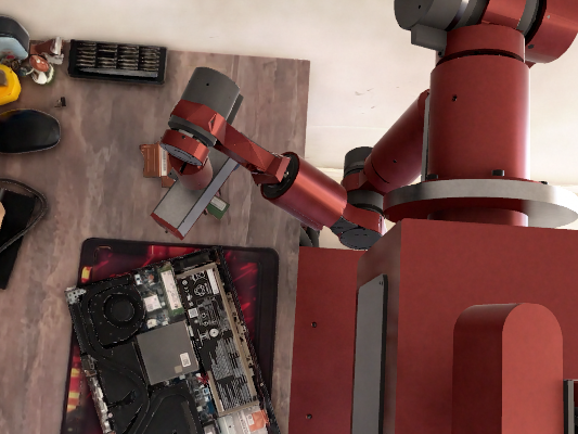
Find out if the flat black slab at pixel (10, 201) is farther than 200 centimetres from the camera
no
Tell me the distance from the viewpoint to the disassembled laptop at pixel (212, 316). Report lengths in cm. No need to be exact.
108
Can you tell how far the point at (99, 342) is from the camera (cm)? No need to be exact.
108
